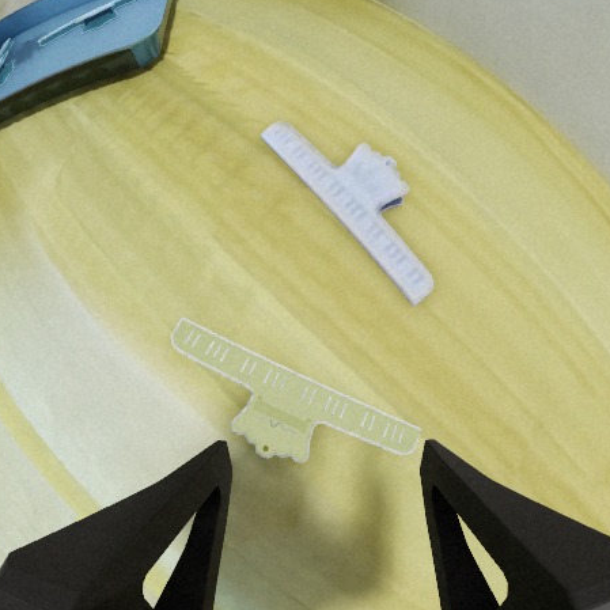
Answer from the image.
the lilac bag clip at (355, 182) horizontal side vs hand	right
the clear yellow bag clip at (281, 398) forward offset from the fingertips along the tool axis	3 in
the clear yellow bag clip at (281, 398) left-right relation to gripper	left
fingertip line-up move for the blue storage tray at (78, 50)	9 in left, then 9 in up
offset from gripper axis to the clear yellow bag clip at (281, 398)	1 in left, then 1 in down
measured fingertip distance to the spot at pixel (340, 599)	5 in
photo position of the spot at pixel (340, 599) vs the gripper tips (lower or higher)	lower
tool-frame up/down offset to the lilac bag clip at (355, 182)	3 in up
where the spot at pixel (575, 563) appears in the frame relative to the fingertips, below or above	below
